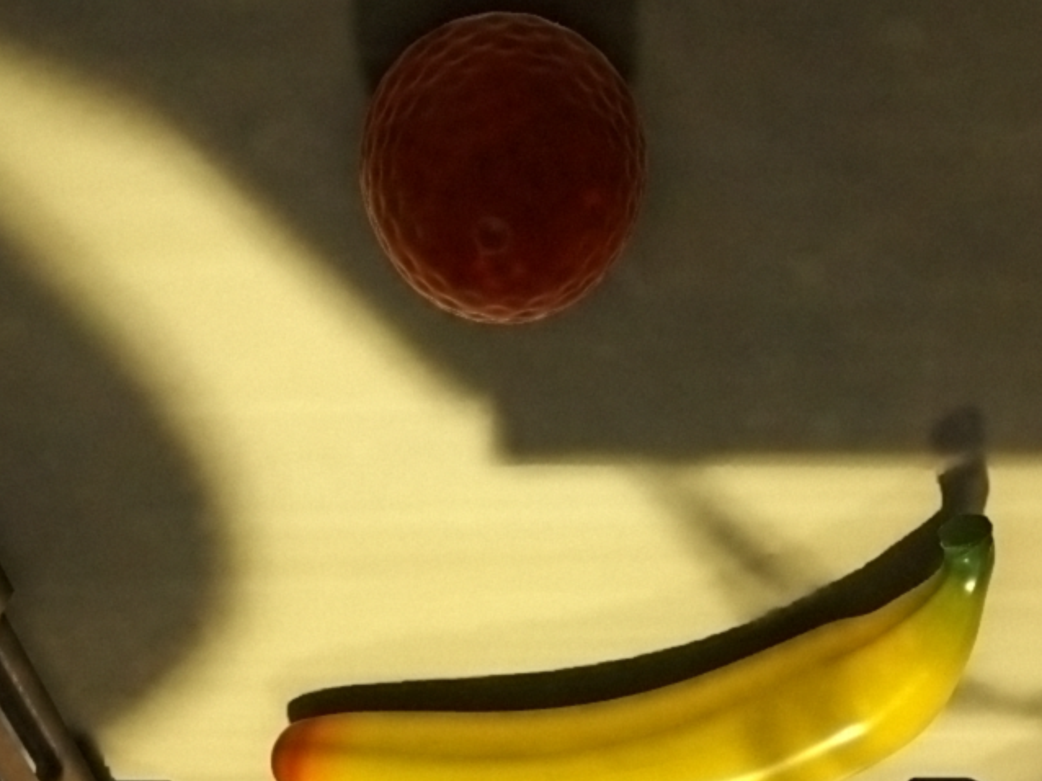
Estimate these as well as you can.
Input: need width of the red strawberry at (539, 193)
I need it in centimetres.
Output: Approximately 4.3 centimetres
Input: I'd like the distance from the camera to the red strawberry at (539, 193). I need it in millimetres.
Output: Approximately 124 millimetres
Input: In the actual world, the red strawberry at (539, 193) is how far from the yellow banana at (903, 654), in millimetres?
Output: Approximately 136 millimetres
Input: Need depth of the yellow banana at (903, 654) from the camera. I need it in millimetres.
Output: Approximately 207 millimetres
